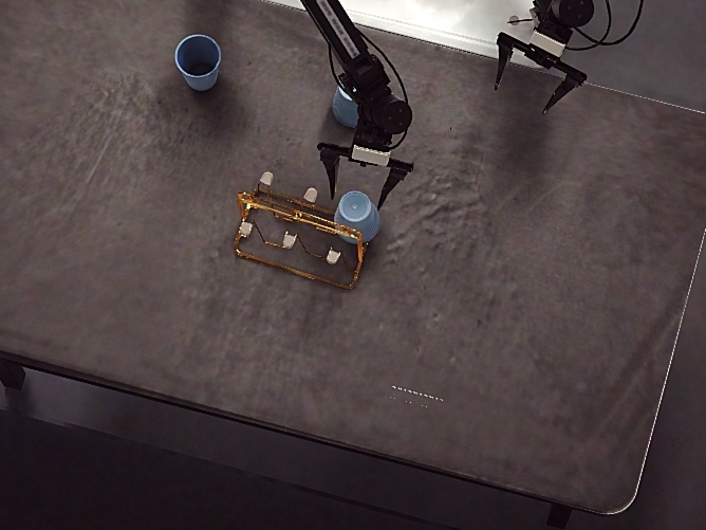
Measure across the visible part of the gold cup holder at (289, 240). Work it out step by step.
Actual size ~ 24.4 cm
Edge pixels: (238, 209), (365, 250)
Apparent size = sqrt((365 - 238)**2 + (250 - 209)**2) = 133 px
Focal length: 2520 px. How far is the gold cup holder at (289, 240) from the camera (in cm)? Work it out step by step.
Distance from the camera = focal length * actual size / apparent size = 2520 * 24.4 / 133 = 462.3 cm
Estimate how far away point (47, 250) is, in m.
4.62
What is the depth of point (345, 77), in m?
4.40
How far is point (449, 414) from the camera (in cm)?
451.0
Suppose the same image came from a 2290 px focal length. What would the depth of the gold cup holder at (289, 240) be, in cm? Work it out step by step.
Distance from the camera = focal length * actual size / apparent size = 2290 * 24.4 / 133 = 420.1 cm
